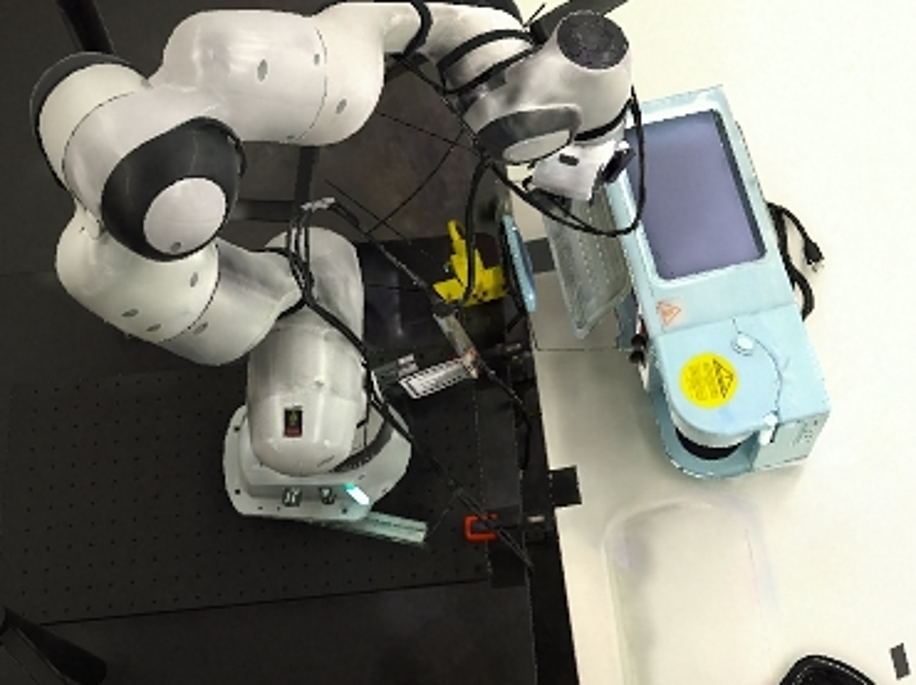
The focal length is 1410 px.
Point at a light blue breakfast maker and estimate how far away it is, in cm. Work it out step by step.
Location: (741, 330)
Edges: (535, 344), (781, 262)
Span in the image = sqrt((781 - 535)^2 + (344 - 262)^2) = 259 px
Physical span ≈ 31.8 cm
Depth = focal length * physical span / span in the image = 1410 * 31.8 / 259 = 173.1 cm
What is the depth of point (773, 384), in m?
1.600
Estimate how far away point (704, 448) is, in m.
1.739
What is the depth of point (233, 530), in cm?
170.4
